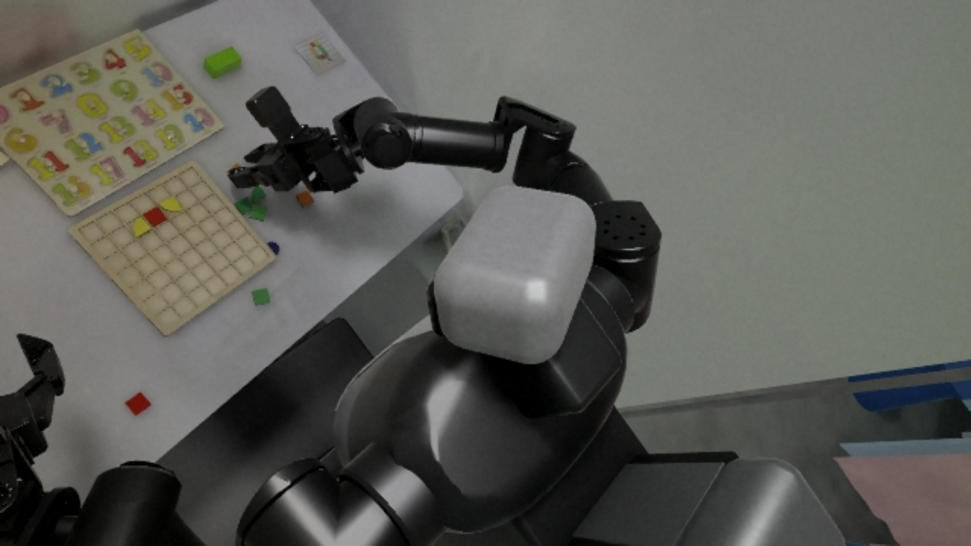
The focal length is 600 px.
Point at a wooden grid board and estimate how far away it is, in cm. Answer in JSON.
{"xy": [179, 251], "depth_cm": 101.6}
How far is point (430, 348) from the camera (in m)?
0.563
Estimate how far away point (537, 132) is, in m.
0.917
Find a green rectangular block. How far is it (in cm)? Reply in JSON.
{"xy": [222, 61], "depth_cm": 112.2}
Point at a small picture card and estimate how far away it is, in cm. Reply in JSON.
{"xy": [317, 44], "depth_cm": 126.9}
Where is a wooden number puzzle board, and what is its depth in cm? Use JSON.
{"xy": [119, 114], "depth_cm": 101.6}
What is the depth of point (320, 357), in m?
1.545
